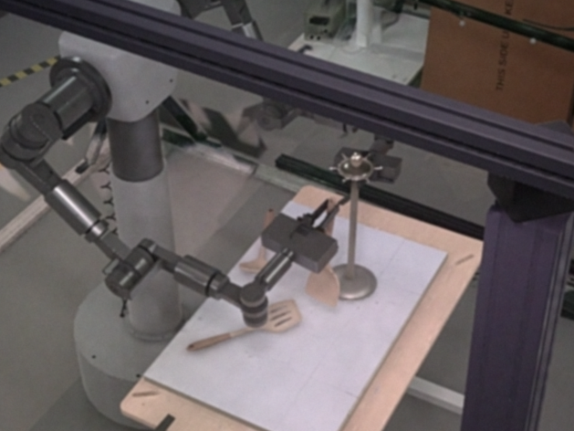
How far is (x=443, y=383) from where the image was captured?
354.0 centimetres

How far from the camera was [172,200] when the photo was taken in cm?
428.3

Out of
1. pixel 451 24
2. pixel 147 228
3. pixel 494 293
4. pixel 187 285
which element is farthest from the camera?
pixel 451 24

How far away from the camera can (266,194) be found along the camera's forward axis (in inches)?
169.32

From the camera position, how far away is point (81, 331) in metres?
3.37

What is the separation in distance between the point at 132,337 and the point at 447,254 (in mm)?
992

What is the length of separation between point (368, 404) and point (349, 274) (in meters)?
0.40

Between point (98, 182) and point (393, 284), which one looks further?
point (98, 182)

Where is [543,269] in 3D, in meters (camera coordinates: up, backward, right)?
(-0.054, -1.094, 0.256)

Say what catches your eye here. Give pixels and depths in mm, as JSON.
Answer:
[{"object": "slotted spatula", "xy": [294, 309], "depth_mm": 2866}, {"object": "solid spatula", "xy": [319, 282], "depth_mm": 2825}, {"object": "steel utensil stand", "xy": [365, 282], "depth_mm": 2976}]

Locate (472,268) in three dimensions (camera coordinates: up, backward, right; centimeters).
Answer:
(-14.7, -307.2, 51.8)

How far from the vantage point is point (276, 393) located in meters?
2.70

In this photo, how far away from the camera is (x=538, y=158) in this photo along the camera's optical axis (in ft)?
3.24

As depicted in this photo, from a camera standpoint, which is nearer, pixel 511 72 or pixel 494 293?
pixel 494 293

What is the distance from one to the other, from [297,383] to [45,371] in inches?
47.65

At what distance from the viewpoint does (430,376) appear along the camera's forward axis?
11.695 ft

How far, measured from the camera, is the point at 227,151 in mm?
4469

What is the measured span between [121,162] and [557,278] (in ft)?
6.39
